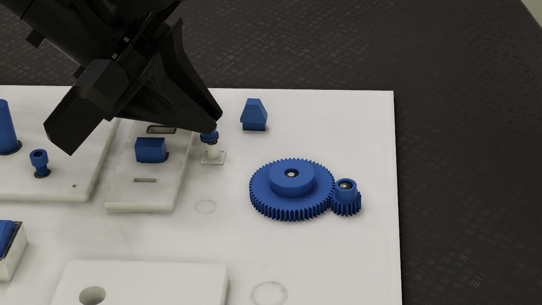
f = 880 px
From the viewpoint of this photo, point (x=334, y=232) is 60.5 cm away.
Behind point (x=64, y=277), at a greater camera distance, sits the small blue fastener near (x=40, y=163), by 8.5 cm.
Out of point (x=248, y=9) and the large blue gear near (x=294, y=205), the one further from the camera is point (x=248, y=9).
Between the large blue gear near (x=294, y=205) and the blue block near (x=255, y=114), the distance is 10.9 cm.
